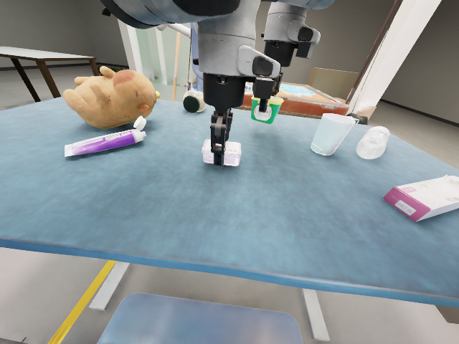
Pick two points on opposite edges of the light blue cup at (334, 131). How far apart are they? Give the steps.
Real span ≈ 12.1 cm
Opposite edges: (326, 155), (341, 115)
Span in the image = √((341 - 326)² + (155 - 115)²) = 43 px
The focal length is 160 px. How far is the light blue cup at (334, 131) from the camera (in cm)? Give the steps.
Distance from the camera = focal length × real span / span in the image = 160 × 12.1 / 43 = 45.0 cm
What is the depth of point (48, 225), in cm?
21.3
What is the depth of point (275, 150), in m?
0.454
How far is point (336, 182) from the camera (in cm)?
35.7
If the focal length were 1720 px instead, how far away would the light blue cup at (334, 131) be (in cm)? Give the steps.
Distance from the camera = focal length × real span / span in the image = 1720 × 12.1 / 43 = 484.0 cm
